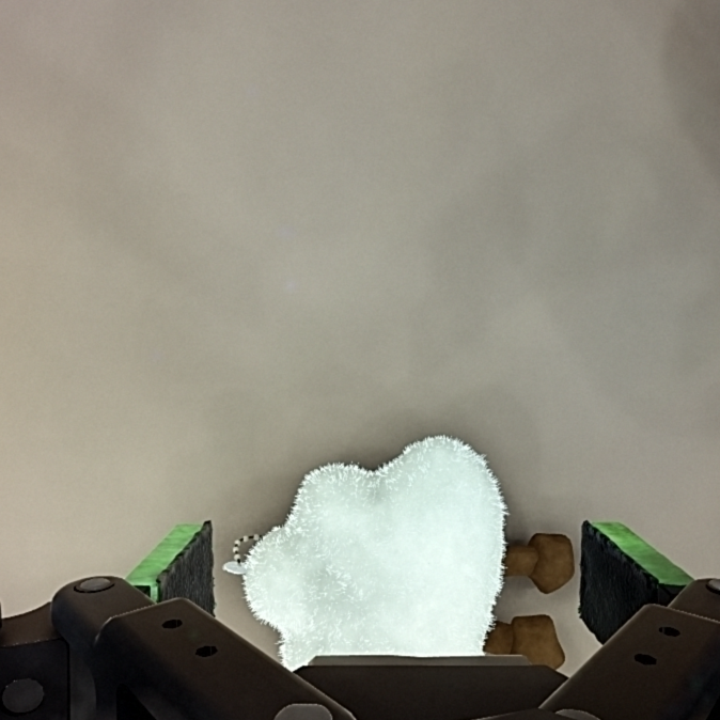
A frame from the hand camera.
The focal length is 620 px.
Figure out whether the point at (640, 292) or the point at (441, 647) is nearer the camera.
the point at (441, 647)
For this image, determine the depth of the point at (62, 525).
approx. 0.226 m
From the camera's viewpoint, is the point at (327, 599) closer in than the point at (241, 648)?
no
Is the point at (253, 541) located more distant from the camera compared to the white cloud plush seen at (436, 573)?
yes
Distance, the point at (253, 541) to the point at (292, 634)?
approx. 0.040 m
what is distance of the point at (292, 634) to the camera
approx. 0.196 m
